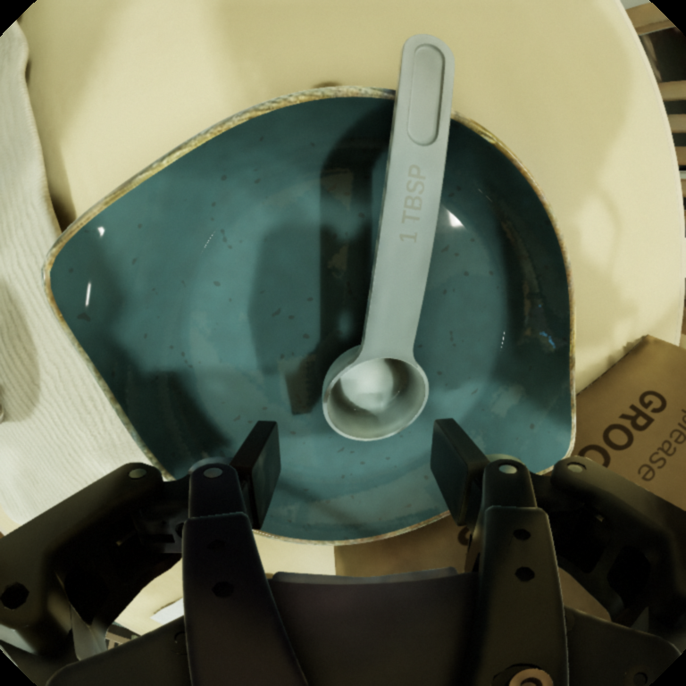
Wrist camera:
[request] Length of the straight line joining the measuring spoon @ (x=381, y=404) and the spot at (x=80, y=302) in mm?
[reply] 123 millimeters
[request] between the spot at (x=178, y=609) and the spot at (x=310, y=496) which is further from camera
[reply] the spot at (x=178, y=609)
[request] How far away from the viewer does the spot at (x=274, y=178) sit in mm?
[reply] 100 millimeters
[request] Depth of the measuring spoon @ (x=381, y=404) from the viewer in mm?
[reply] 138 millimeters
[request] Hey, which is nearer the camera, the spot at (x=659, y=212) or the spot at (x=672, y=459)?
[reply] the spot at (x=672, y=459)
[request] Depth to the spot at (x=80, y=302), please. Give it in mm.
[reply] 70 millimeters
